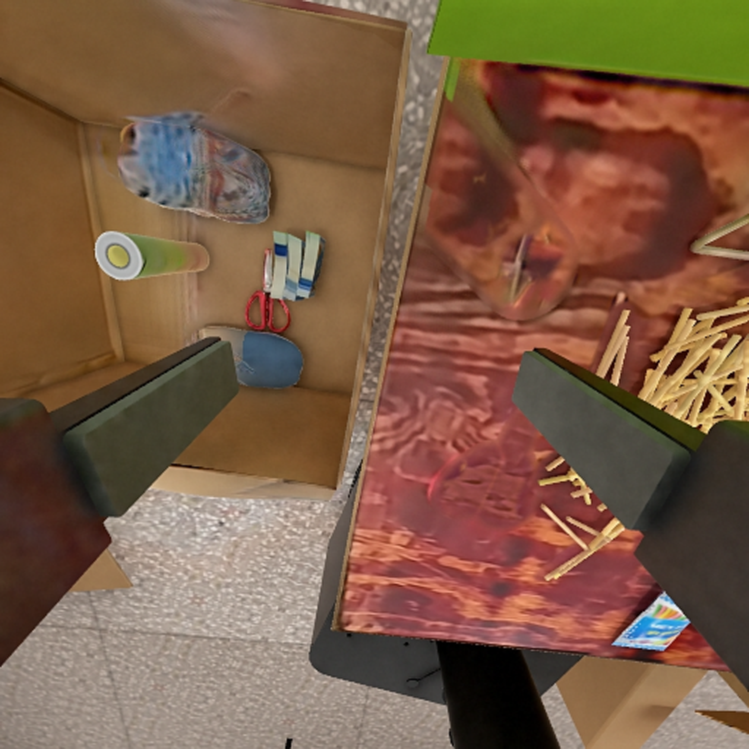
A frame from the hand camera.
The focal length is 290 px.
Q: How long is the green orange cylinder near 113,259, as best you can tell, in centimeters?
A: 17.7 centimeters
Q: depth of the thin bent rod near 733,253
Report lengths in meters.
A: 0.187 meters
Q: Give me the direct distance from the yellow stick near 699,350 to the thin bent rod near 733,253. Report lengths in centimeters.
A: 6.4 centimeters
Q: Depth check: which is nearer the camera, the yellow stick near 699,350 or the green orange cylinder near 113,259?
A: The yellow stick
